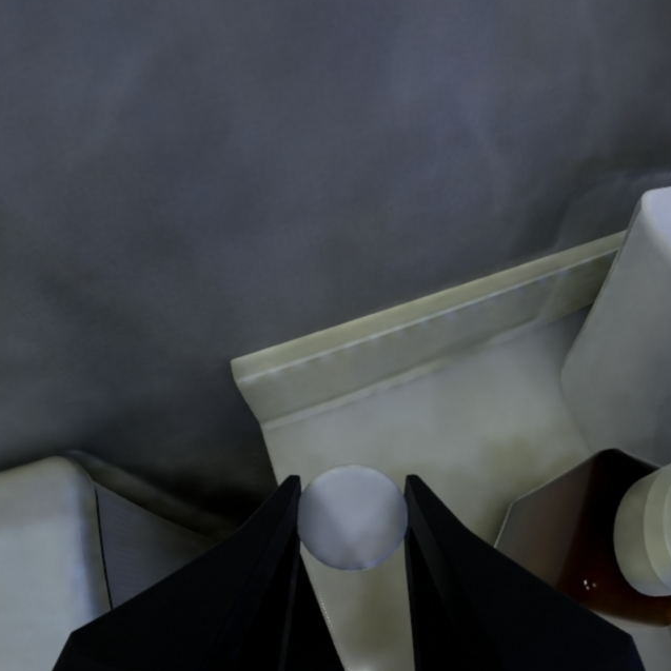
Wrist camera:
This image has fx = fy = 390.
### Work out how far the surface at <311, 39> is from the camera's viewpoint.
~0.08 m.

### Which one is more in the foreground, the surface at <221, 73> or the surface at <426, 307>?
The surface at <221, 73>.

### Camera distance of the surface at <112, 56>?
~0.07 m.

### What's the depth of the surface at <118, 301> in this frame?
~0.13 m.

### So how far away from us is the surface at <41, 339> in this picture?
~0.12 m.

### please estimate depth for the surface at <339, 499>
~0.10 m.

